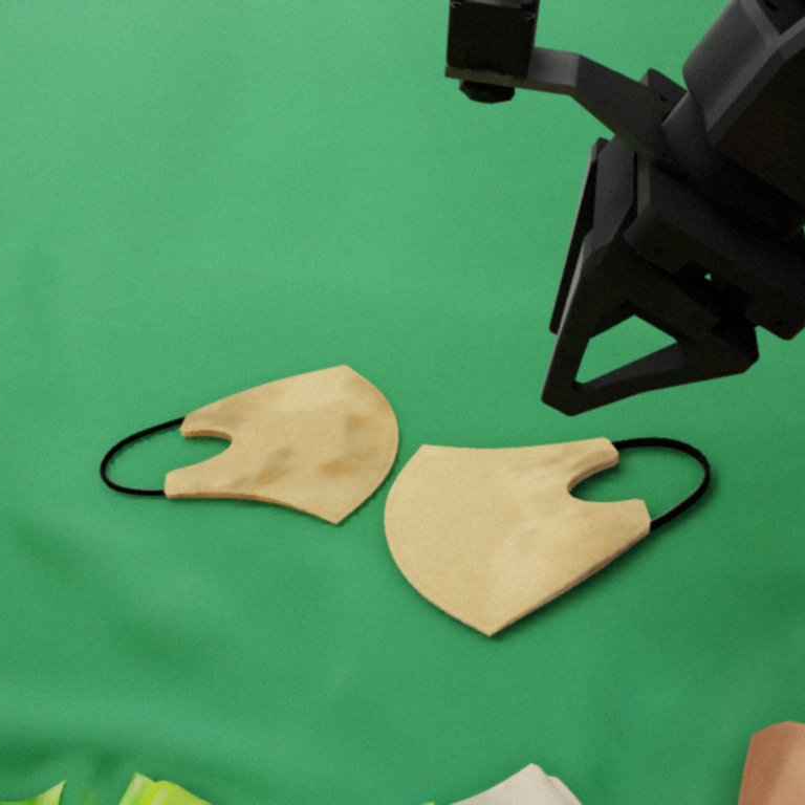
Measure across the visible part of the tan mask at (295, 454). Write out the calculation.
Physical span ≈ 13.4 cm
Endpoints: (135, 494), (398, 429)
Apparent span = √((398 − 135)² + (494 − 429)²) = 271 px
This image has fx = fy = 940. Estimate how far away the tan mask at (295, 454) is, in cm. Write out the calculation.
Distance = focal length × physical span ÷ apparent span = 940 × 13.4 ÷ 271 = 46.5 cm
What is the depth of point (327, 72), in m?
0.861
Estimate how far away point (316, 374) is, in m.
0.525
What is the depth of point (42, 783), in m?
0.360
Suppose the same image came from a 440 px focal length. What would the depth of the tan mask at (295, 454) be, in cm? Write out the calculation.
Distance = focal length × physical span ÷ apparent span = 440 × 13.4 ÷ 271 = 21.8 cm
